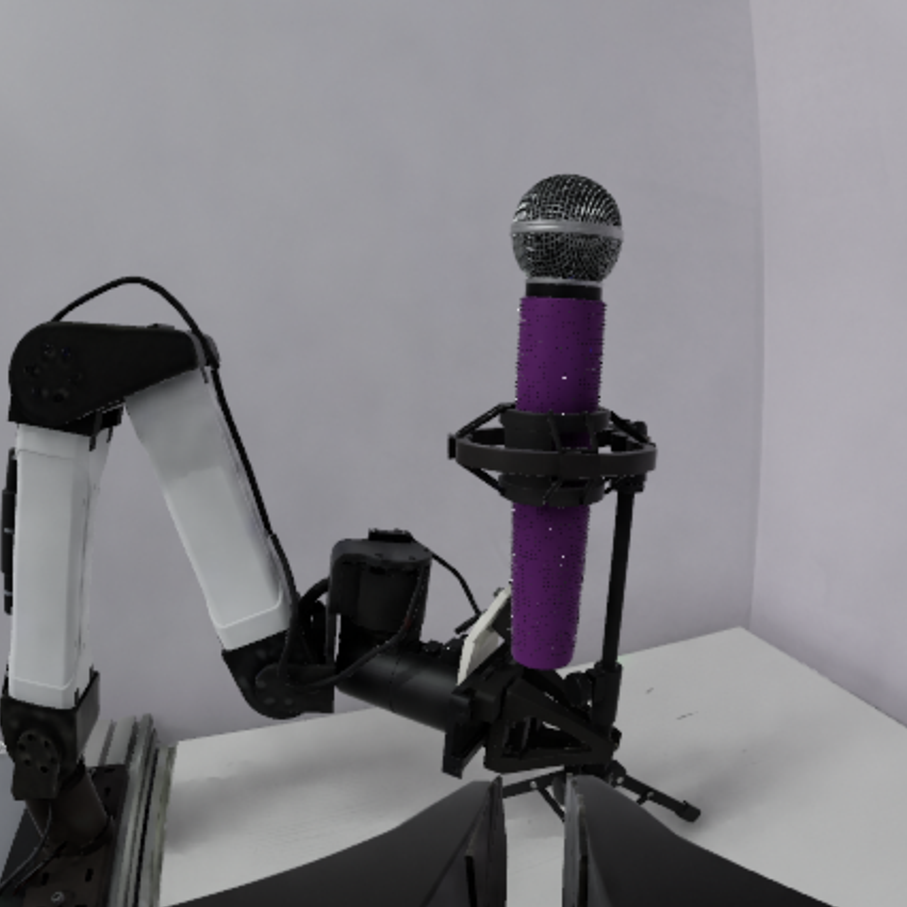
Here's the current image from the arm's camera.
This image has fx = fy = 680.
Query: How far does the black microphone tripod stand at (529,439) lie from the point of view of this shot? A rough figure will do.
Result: 29 cm
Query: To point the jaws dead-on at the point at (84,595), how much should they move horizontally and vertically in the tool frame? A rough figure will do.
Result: left by 32 cm / down by 5 cm
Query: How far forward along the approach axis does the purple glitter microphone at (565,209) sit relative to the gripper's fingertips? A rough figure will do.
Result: 20 cm
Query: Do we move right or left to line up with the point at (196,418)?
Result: left
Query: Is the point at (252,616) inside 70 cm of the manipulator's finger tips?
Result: yes
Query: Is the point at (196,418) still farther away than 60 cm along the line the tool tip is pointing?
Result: no
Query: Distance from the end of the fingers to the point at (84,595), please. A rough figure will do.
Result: 44 cm
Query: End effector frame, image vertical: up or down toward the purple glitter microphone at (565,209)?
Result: up
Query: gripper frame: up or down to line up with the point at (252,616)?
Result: down
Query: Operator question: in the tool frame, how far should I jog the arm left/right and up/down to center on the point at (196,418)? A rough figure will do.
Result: left by 21 cm / up by 6 cm
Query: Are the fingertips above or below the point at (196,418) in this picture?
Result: below
